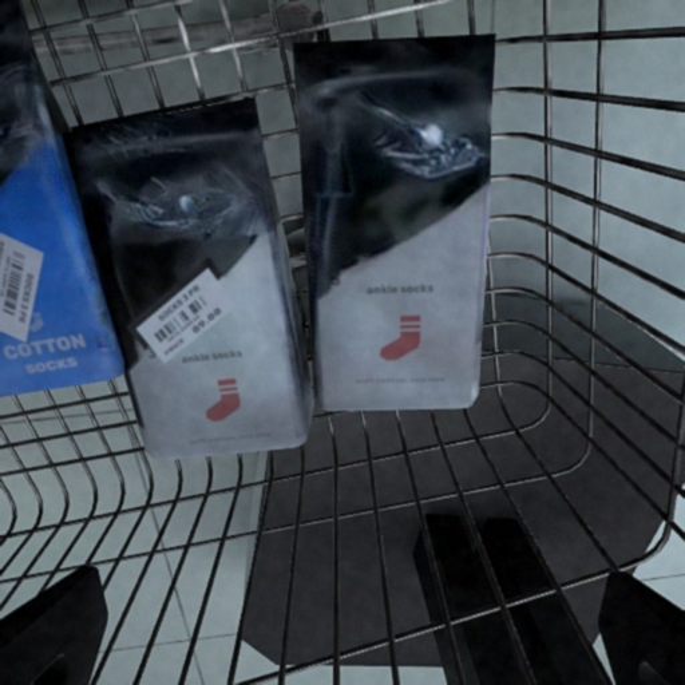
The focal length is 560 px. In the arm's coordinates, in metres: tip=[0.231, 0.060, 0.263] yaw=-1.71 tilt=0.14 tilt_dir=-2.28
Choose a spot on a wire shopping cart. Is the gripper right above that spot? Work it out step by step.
Wire shopping cart: at (668, 529)
Going straight down, the gripper lands at: (305, 255)
Gap right in the image ≈ 0.158 m
Gap up in the image ≈ -0.102 m
Image right, in the arm's axes = (cos(yaw), sin(yaw)) = (cos(-1.71), sin(-1.71)) = (-0.139, -0.990)
Image up, in the arm's axes = (-sin(yaw), cos(yaw)) = (0.990, -0.139)
Move = gap right × image right + gap up × image up = 0.158 × (-0.139, -0.990) + (-0.102) × (0.990, -0.139) = (-0.123, -0.142) m
New position = tip + move = (0.231, 0.060) + (-0.123, -0.142) = (0.108, -0.082) m
Length of the move = √((-0.123)² + (-0.142)²) = 0.188 m
Lined up (within 0.02 m)? 0.188 ≥ 0.02, so no
